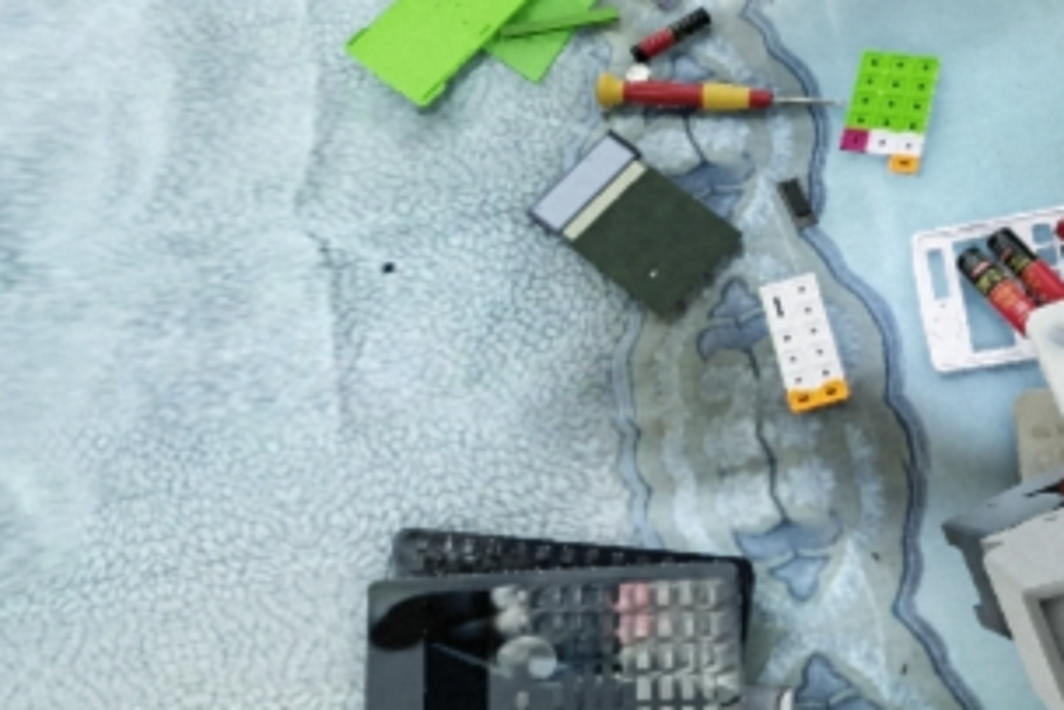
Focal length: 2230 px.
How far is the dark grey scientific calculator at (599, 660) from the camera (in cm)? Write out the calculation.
Real size ≈ 16.1 cm
Opposite edges: (364, 667), (741, 656)
Size in pixels = √((741 - 364)² + (667 - 656)²) = 377 px
Depth = focal length · real size / size in pixels = 2230 · 16.1 / 377 = 95.2 cm
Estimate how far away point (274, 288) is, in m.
1.088
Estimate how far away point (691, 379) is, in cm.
101.3
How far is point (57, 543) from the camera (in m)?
1.040
